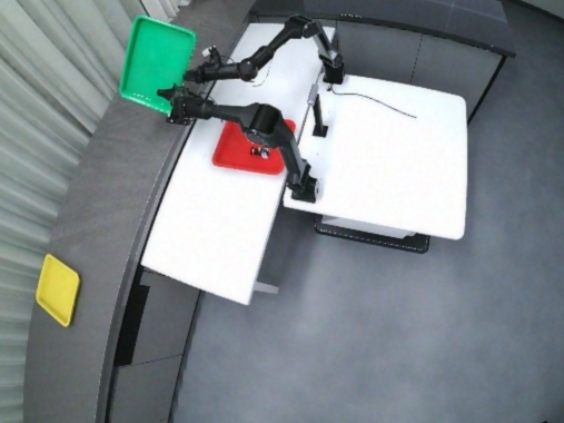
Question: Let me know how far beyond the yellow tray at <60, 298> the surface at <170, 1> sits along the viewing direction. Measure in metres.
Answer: 0.40

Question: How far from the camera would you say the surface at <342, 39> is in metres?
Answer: 1.47

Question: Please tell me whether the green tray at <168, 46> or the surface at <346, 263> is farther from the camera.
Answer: surface at <346, 263>

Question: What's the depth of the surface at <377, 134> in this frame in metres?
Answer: 1.13

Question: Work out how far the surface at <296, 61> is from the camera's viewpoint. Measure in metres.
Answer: 1.33

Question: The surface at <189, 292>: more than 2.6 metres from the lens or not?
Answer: nope

